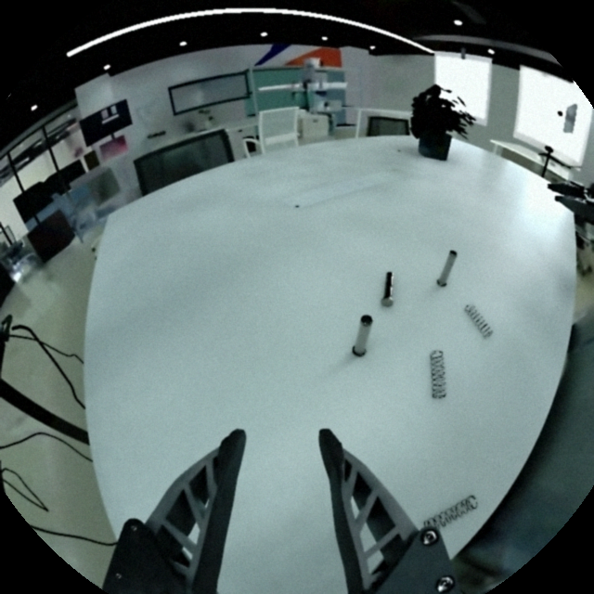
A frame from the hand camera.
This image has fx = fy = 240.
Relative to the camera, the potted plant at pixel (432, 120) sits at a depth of 0.66 metres.
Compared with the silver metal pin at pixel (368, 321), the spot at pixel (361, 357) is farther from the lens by 0.04 metres.
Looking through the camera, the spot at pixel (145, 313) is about 0.33 metres away.
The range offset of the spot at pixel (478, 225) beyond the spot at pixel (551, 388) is 0.26 metres.
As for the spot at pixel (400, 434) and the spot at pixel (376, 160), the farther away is the spot at pixel (376, 160).
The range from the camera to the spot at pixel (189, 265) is 0.40 metres.
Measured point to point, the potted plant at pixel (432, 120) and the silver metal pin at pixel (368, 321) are 0.95 metres apart.
